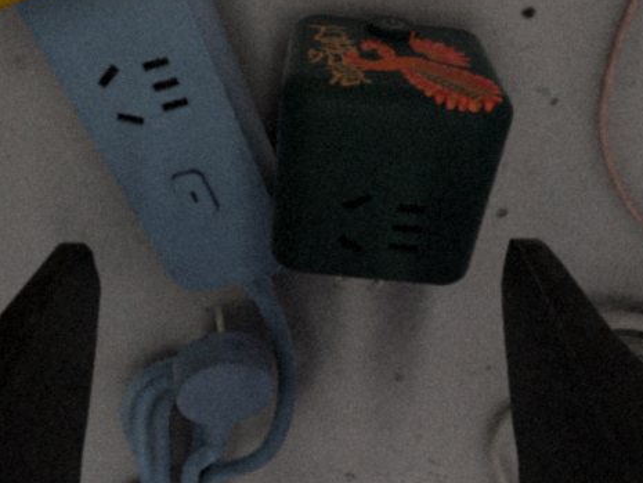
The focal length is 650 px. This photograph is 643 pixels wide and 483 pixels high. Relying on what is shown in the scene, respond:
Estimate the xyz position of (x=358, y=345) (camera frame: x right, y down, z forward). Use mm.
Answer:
(16, 44, 282)

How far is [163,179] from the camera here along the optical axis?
0.199m

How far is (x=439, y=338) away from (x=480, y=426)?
0.210ft

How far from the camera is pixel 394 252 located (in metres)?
0.176

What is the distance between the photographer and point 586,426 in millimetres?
92

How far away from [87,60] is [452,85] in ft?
0.322

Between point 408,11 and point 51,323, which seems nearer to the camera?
point 51,323

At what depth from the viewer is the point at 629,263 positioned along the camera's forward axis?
0.824 feet

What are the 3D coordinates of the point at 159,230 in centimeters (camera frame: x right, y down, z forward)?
(-5.2, -0.4, 21.1)

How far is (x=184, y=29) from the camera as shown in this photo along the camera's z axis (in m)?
0.170

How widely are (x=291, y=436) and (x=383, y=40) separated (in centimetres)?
21.0

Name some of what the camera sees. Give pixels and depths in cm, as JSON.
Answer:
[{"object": "dark green plug adapter", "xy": [394, 148], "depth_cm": 15.7}]

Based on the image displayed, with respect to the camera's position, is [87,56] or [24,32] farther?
[24,32]

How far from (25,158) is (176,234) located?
2.57 inches

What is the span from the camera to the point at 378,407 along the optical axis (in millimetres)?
307

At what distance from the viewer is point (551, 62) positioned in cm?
20.3

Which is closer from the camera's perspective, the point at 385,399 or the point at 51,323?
the point at 51,323

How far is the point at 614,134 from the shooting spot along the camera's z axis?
0.218m
